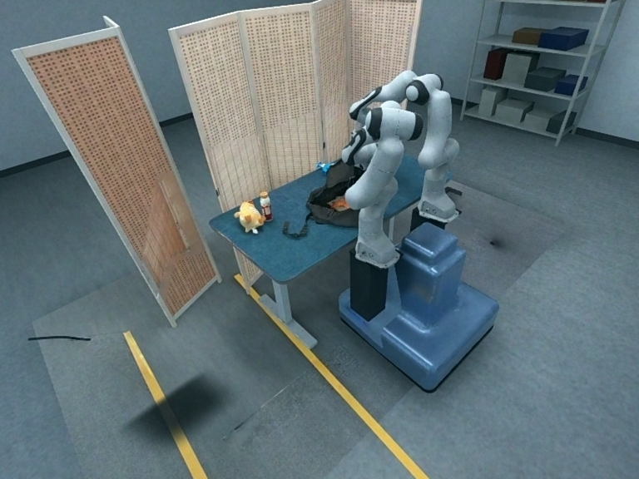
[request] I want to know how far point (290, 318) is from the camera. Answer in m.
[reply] Around 2.4m.
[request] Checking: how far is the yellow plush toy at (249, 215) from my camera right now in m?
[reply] Around 2.0m.
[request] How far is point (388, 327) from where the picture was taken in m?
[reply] Around 2.0m.
